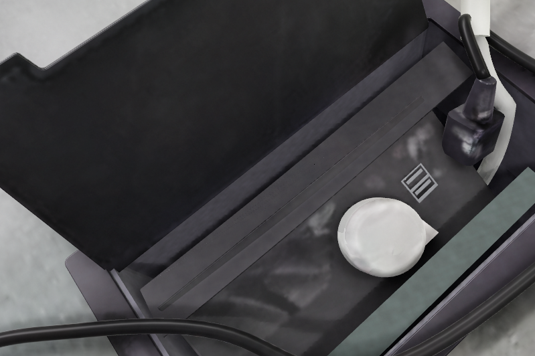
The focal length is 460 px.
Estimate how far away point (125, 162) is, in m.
0.190
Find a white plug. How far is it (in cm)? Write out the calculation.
Location: (380, 228)
Edge pixels: (346, 211), (417, 261)
Span in pixels = √((417 − 346)² + (261 − 211)²) = 87 px
True span ≈ 3.9 cm
Distance = focal length × true span ÷ span in pixels = 460 × 3.9 ÷ 87 = 20.6 cm
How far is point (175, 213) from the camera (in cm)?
21.2
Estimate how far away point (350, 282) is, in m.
0.219
